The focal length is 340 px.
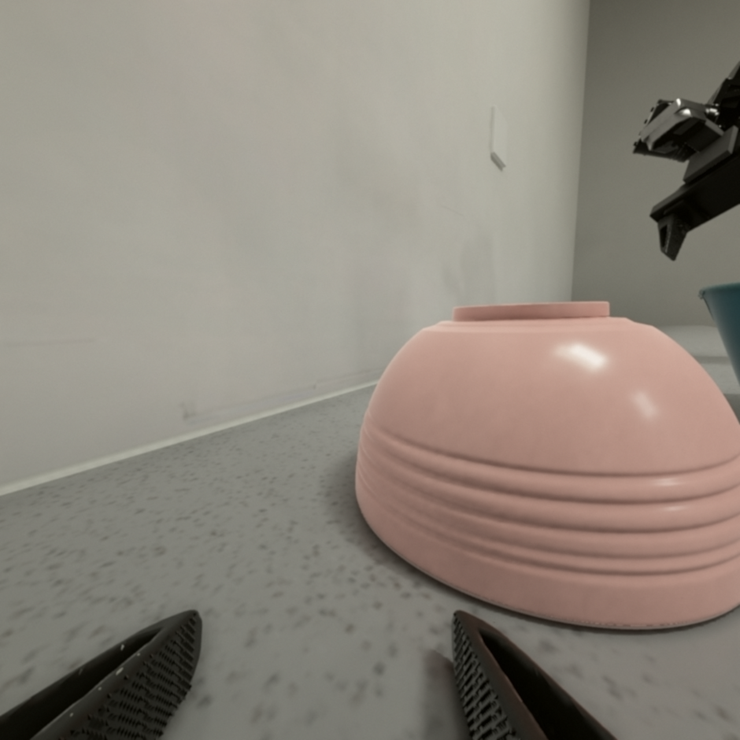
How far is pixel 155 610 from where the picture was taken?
9.4cm

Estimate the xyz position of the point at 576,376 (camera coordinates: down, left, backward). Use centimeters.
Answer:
(0.2, -5.6, -9.3)

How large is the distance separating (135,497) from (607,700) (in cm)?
17.7

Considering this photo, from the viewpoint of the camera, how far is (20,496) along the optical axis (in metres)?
0.158

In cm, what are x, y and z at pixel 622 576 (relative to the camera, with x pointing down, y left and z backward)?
(5.0, -6.1, -8.2)

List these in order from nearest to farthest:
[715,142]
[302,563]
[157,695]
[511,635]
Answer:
[157,695], [511,635], [302,563], [715,142]

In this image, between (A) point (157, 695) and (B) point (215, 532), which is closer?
(A) point (157, 695)

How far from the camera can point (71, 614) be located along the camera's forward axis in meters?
0.093

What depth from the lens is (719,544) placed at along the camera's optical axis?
0.084 metres

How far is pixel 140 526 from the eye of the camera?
13.3 cm

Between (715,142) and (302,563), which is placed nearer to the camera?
(302,563)

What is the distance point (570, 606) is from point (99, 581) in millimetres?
134

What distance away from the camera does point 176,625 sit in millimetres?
69

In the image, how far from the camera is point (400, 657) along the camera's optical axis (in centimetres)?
7.9

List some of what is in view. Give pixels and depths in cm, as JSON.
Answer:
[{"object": "pink bowl", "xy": [484, 432], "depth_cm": 9.5}]

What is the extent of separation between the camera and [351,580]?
0.103 metres

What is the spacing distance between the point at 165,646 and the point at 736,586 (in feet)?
0.437
